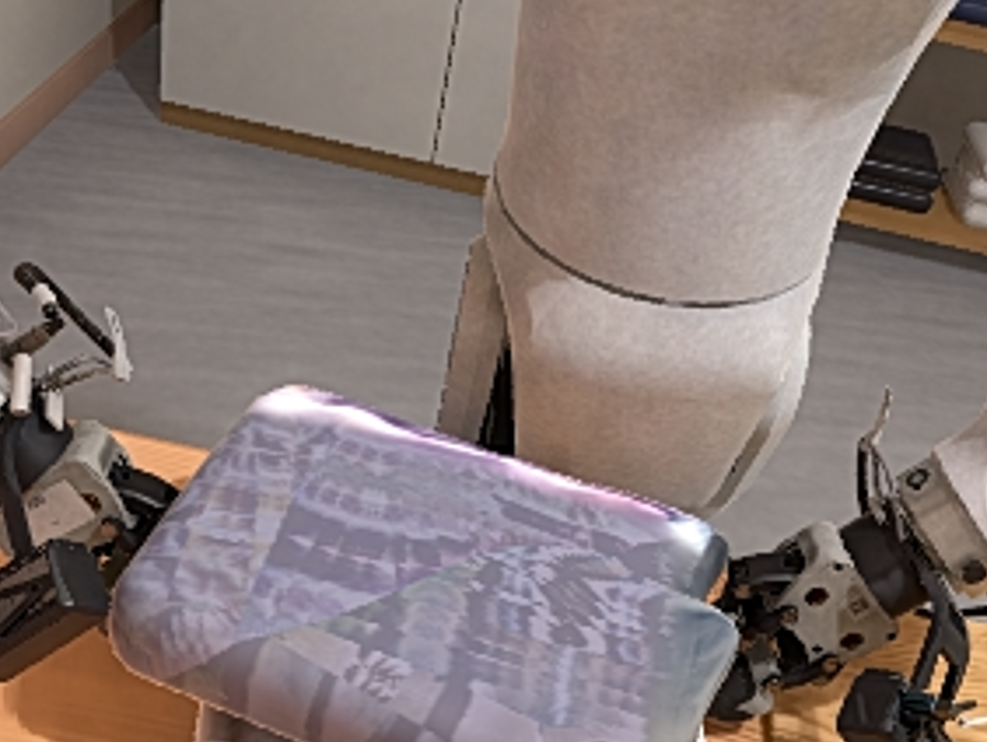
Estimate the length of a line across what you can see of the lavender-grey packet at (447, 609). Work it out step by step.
Real size ≈ 26.9 cm
Opposite edges: (178, 496), (702, 717)
Size in the image = √((702 − 178)² + (717 − 496)²) = 569 px
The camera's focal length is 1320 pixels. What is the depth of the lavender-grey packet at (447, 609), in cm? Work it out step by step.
Depth = focal length × real size ÷ size in the image = 1320 × 26.9 ÷ 569 = 62.4 cm
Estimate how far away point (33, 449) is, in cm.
61.7
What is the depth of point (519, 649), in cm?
60.8
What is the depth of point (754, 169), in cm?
72.6
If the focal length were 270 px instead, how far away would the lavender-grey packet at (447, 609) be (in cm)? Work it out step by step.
Depth = focal length × real size ÷ size in the image = 270 × 26.9 ÷ 569 = 12.8 cm
